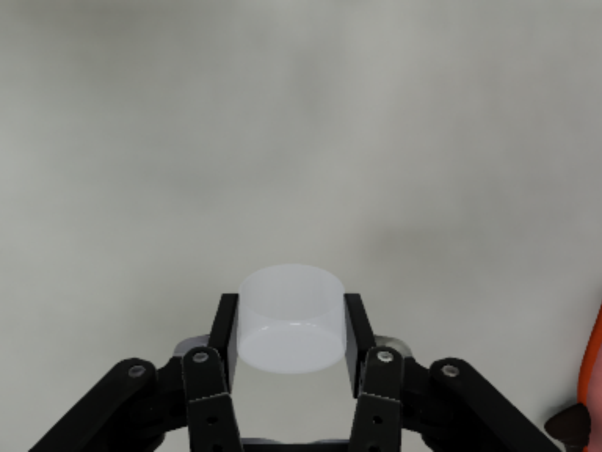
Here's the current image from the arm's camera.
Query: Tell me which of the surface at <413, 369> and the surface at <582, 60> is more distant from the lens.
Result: the surface at <582, 60>
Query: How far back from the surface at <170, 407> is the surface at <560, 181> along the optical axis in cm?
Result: about 10.6 cm
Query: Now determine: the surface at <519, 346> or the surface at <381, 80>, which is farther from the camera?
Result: the surface at <519, 346>
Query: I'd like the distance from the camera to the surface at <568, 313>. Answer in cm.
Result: about 29.8 cm
